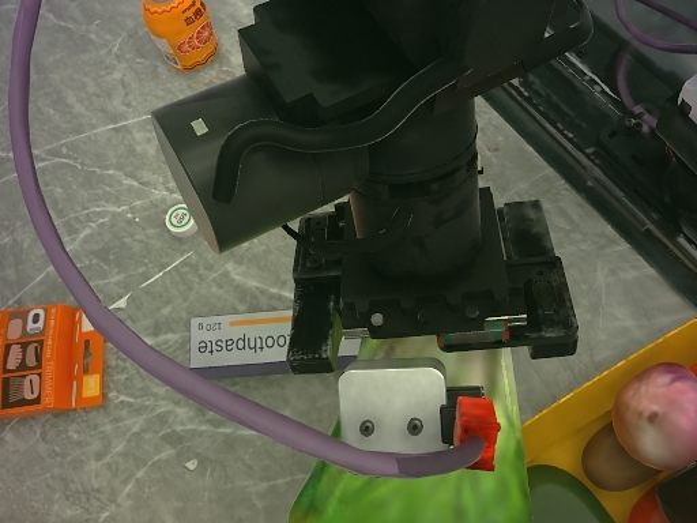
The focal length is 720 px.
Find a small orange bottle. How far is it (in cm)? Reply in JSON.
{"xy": [174, 30], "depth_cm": 75.0}
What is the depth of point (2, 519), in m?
0.64
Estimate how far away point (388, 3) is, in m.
0.20
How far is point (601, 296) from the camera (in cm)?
63.9
